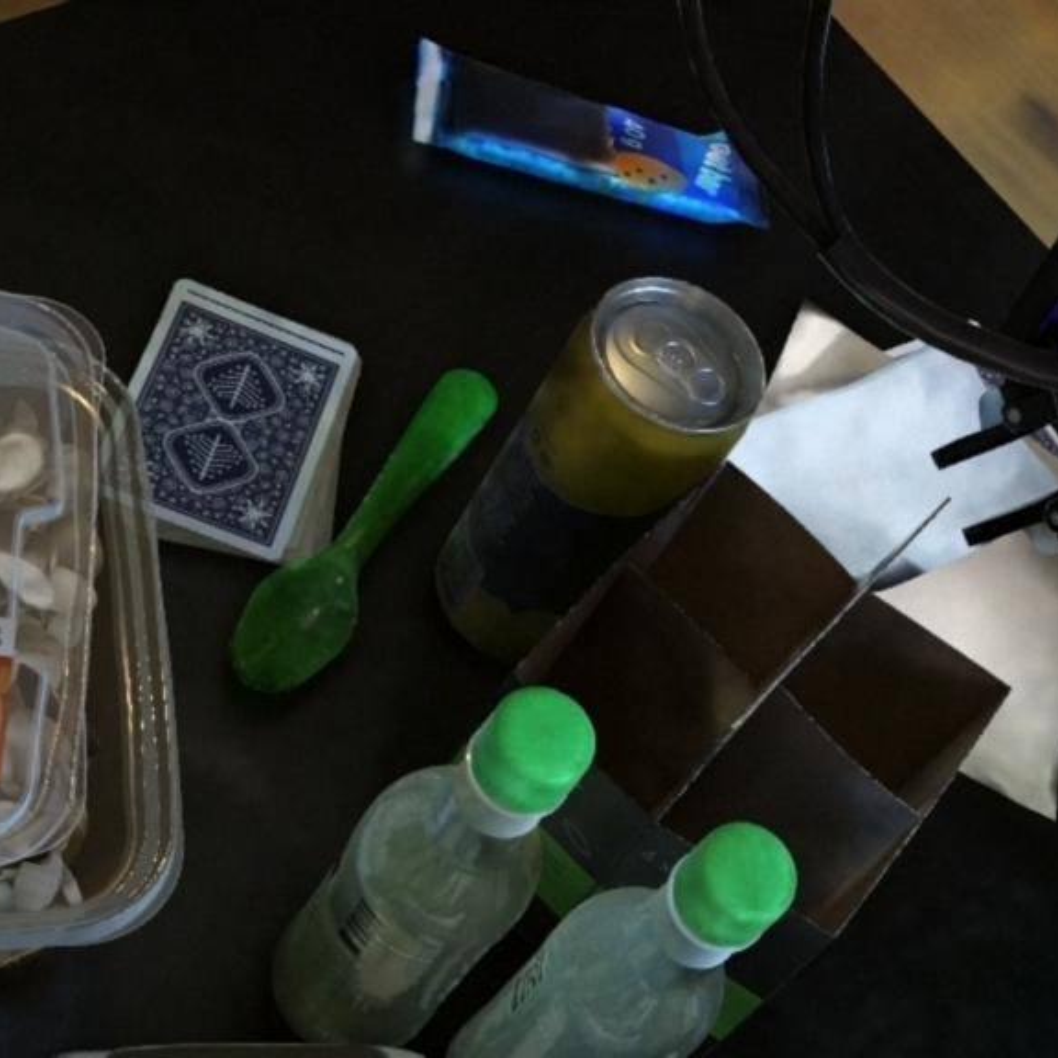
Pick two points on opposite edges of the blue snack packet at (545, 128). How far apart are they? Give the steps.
True span ~ 14.4 cm
Edge pixels: (415, 88), (765, 196)
Apparent span = sqrt((765 - 415)**2 + (196 - 88)**2) = 366 px
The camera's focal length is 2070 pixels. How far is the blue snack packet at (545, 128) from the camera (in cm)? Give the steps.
Distance = focal length * true span / apparent span = 2070 * 14.4 / 366 = 81.4 cm
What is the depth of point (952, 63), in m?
2.218
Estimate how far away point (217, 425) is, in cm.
66.8
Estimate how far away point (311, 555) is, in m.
0.667
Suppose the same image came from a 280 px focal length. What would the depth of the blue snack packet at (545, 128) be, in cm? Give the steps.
Distance = focal length * true span / apparent span = 280 * 14.4 / 366 = 11.0 cm
